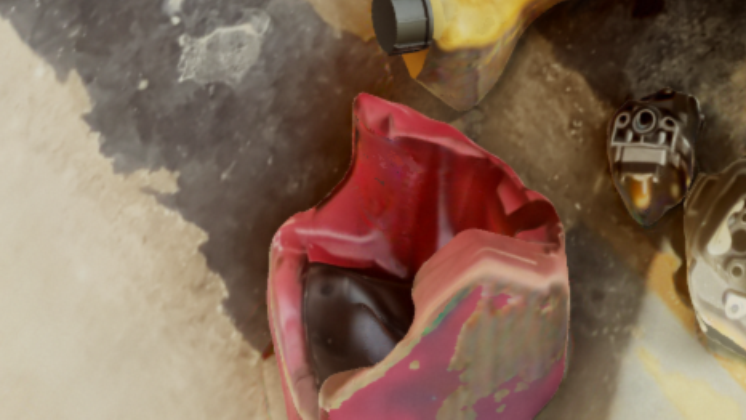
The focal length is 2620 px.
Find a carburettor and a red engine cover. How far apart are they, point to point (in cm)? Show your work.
Carburettor: at (652, 183), depth ~ 170.2 cm
Red engine cover: at (401, 273), depth ~ 176.6 cm
Difference across the image ~ 17.9 cm
Depth difference = 176.6 - 170.2 = 6.4 cm
Straight-line distance = sqrt(difference across the image**2 + depth difference**2) = sqrt(17.9**2 + 6.4**2) = 19.0 cm
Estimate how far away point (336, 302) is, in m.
1.74
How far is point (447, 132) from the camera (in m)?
1.71
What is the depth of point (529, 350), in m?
1.67
